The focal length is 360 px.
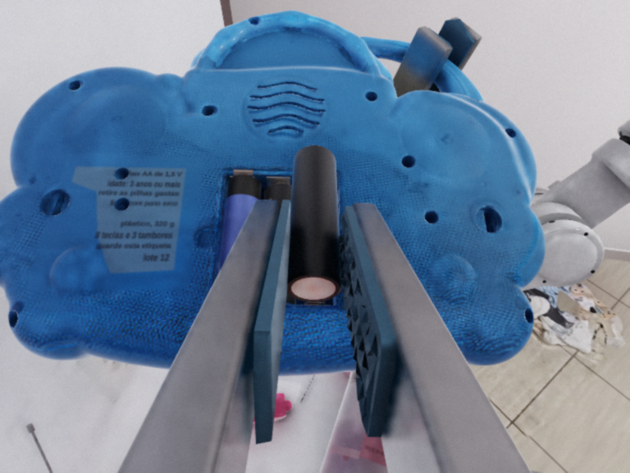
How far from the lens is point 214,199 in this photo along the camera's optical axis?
14.3cm

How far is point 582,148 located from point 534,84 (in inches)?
15.26

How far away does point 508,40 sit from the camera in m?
1.262

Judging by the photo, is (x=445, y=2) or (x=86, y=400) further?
(x=445, y=2)

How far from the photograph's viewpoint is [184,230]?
0.453 feet

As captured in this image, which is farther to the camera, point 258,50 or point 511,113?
point 511,113

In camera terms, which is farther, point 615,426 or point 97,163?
point 615,426

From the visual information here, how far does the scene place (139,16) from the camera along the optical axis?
375mm

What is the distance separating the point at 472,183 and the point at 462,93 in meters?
0.063

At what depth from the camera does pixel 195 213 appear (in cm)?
14.1

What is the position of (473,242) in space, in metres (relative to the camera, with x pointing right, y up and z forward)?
(0.063, -0.002, 0.143)

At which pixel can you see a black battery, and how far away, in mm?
(312, 258), 87 mm

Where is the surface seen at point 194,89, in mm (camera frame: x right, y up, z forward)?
(-54, 67, 163)

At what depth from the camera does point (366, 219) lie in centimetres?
8.2

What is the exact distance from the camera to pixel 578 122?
1.430m

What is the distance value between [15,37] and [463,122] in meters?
0.304

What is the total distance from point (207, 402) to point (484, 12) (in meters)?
1.524

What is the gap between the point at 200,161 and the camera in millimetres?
149
